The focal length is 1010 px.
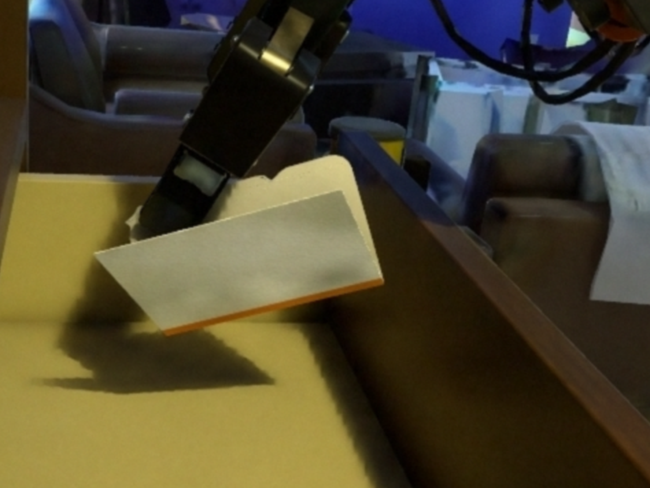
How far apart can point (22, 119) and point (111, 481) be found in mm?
182

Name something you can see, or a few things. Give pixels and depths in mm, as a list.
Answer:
- folded card [276,258]: 370 mm

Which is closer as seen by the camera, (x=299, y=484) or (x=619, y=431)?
(x=619, y=431)

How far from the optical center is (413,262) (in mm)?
433

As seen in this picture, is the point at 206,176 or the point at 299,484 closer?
the point at 206,176

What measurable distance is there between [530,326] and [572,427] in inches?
1.90

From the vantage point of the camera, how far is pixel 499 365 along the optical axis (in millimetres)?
345

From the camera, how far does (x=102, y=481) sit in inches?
16.00

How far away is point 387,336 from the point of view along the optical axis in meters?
0.466

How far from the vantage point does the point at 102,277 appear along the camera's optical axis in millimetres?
533

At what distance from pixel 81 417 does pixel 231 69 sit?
0.210 meters

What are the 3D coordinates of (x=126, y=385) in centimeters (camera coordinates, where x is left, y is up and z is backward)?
(9.5, -6.8, -48.1)

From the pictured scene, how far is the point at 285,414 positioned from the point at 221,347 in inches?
2.84

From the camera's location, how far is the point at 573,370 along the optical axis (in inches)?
12.21

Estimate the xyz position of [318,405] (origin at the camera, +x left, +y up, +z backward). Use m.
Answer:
(0.003, -0.077, -0.484)

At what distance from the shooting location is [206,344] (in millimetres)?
530

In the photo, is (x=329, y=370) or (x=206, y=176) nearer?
(x=206, y=176)

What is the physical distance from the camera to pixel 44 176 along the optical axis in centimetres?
51.3
